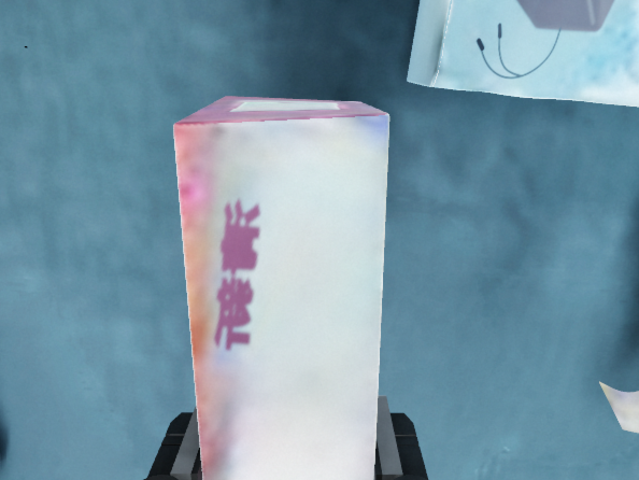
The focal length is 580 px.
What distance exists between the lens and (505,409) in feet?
1.122

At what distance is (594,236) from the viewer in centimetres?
31.0

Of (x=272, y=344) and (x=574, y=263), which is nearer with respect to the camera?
(x=272, y=344)

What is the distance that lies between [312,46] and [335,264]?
183 millimetres

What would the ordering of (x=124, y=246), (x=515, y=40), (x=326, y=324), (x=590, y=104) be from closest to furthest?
1. (x=326, y=324)
2. (x=515, y=40)
3. (x=590, y=104)
4. (x=124, y=246)

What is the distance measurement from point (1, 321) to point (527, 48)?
0.988ft

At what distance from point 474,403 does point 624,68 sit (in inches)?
8.05

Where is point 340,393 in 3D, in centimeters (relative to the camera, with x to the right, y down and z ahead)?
(0.5, 3.6, 13.7)

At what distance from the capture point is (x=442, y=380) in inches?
13.23

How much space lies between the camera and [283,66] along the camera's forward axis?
283 mm

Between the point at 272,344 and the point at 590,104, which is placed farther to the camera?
the point at 590,104

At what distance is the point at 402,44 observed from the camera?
280mm

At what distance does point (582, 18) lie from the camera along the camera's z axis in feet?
0.690

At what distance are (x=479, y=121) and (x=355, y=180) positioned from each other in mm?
191

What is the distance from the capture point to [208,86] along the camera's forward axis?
286 mm

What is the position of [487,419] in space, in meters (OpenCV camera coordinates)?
(0.100, 0.107, 0.344)

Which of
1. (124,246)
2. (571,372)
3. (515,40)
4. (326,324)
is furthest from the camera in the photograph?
(571,372)

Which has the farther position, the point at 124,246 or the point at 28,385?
the point at 28,385

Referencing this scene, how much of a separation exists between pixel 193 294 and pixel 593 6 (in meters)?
0.178

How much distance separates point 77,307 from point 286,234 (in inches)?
9.31

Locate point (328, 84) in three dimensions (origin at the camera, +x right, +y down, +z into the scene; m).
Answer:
(0.005, -0.077, 0.286)

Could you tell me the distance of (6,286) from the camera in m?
0.317

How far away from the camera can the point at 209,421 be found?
0.141 meters
